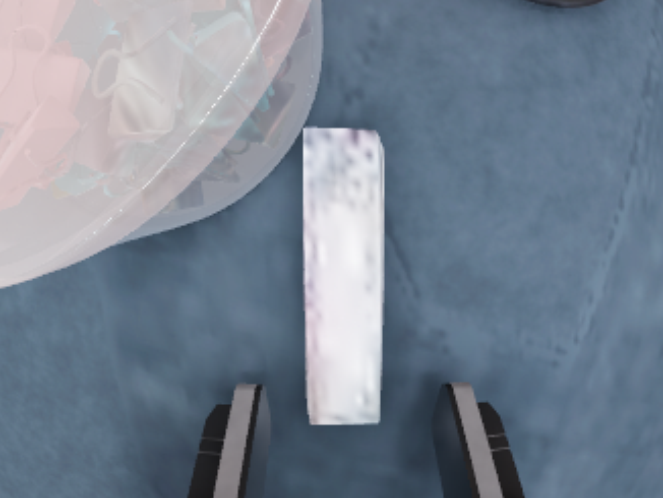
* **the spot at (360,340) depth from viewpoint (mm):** 112
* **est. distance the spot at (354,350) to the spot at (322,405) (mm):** 19
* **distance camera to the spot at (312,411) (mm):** 115
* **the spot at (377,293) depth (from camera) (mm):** 111
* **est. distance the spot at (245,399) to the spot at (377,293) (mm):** 43
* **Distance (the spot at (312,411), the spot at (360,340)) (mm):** 25
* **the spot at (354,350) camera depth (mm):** 113
